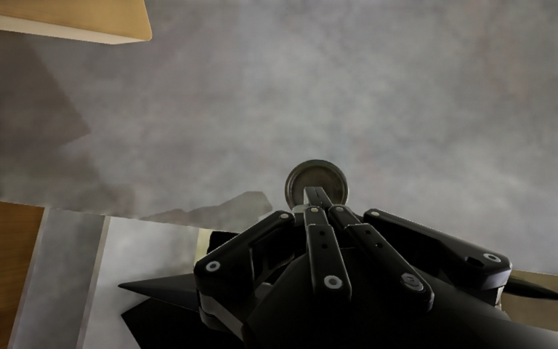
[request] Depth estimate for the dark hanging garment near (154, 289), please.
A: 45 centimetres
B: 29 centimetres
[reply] A
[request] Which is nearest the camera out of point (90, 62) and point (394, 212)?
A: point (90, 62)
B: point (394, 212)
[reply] B
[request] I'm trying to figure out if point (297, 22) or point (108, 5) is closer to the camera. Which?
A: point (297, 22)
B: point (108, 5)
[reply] B
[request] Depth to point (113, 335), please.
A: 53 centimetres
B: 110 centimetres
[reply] A
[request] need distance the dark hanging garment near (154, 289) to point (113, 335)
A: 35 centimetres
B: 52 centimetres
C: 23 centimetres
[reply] C
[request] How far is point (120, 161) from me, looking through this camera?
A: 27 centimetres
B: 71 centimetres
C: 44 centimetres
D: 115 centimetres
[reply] A
